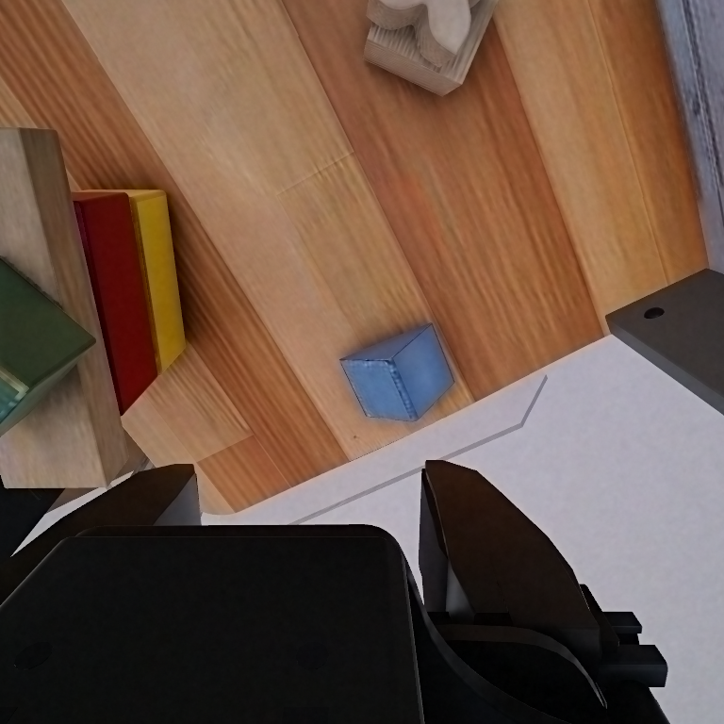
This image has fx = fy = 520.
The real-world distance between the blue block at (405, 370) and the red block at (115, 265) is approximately ten centimetres.
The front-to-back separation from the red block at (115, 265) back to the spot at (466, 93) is three centimetres.
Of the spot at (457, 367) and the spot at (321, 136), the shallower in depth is the spot at (321, 136).
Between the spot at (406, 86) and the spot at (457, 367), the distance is eleven centimetres.
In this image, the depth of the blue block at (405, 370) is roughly twenty centimetres.
